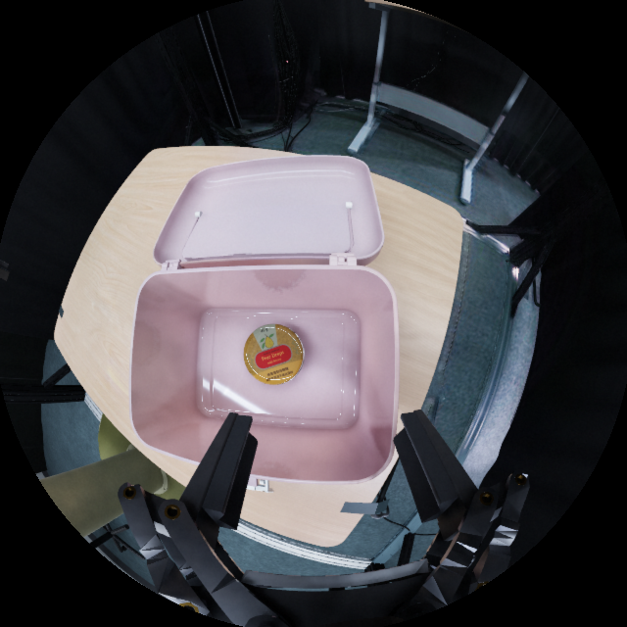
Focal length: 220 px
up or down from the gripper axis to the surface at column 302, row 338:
Down.
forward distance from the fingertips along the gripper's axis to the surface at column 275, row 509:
4.0 centimeters.
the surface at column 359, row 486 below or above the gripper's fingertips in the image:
Below.
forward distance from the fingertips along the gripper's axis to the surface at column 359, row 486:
5.8 centimeters.
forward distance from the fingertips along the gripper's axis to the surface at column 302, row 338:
15.5 centimeters.
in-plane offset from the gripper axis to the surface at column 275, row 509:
6.0 centimeters to the left, 23.9 centimeters down.
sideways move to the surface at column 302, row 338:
2.1 centimeters to the left.
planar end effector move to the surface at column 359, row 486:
5.3 centimeters to the right, 19.6 centimeters down.
